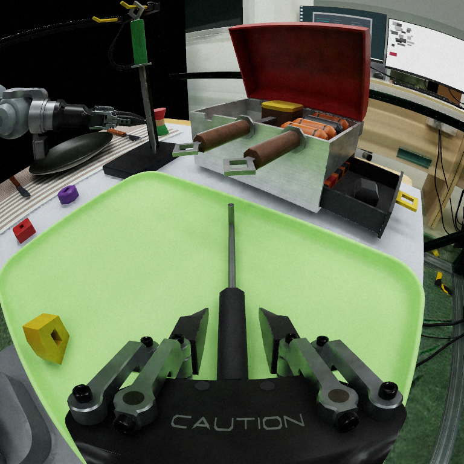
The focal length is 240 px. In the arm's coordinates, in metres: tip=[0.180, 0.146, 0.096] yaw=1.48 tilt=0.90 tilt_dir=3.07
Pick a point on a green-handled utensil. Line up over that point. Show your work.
Green-handled utensil: pixel (142, 61)
Spot straight below the gripper: (234, 319)
Error right in the image ≈ -0.118 m
Error up in the image ≈ 0.257 m
Image right, in the arm's axes = (cos(yaw), sin(yaw)) = (cos(1.48), sin(1.48)) = (0.091, 0.996)
Image up, in the arm's axes = (-sin(yaw), cos(yaw)) = (-0.996, 0.091)
Move = error right · image right + error up · image up = -0.118 · (0.091, 0.996) + 0.257 · (-0.996, 0.091) = (-0.267, -0.094) m
New position = tip + move = (0.180, 0.146) + (-0.267, -0.094) = (-0.087, 0.052) m
Length of the move = √((-0.267)² + (-0.094)²) = 0.283 m
Lined up already (within 0.02 m)? 0.283 ≥ 0.02, so no
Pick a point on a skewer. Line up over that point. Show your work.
Skewer: pixel (264, 154)
Spot straight below the gripper: (234, 319)
Error right in the image ≈ 0.026 m
Error up in the image ≈ 0.093 m
Image right, in the arm's axes = (cos(yaw), sin(yaw)) = (cos(1.48), sin(1.48)) = (0.091, 0.996)
Image up, in the arm's axes = (-sin(yaw), cos(yaw)) = (-0.996, 0.091)
Move = error right · image right + error up · image up = 0.026 · (0.091, 0.996) + 0.093 · (-0.996, 0.091) = (-0.090, 0.034) m
New position = tip + move = (0.180, 0.146) + (-0.090, 0.034) = (0.090, 0.180) m
Length of the move = √((-0.090)² + 0.034²) = 0.096 m
Lined up already (within 0.02 m)? 0.096 ≥ 0.02, so no
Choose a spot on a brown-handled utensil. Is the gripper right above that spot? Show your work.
Brown-handled utensil: pixel (205, 143)
Spot straight below the gripper: (234, 319)
Error right in the image ≈ -0.025 m
Error up in the image ≈ 0.129 m
Image right, in the arm's axes = (cos(yaw), sin(yaw)) = (cos(1.48), sin(1.48)) = (0.091, 0.996)
Image up, in the arm's axes = (-sin(yaw), cos(yaw)) = (-0.996, 0.091)
Move = error right · image right + error up · image up = -0.025 · (0.091, 0.996) + 0.129 · (-0.996, 0.091) = (-0.131, -0.013) m
New position = tip + move = (0.180, 0.146) + (-0.131, -0.013) = (0.049, 0.133) m
Length of the move = √((-0.131)² + (-0.013)²) = 0.132 m
Lined up (within 0.02 m)? 0.132 ≥ 0.02, so no
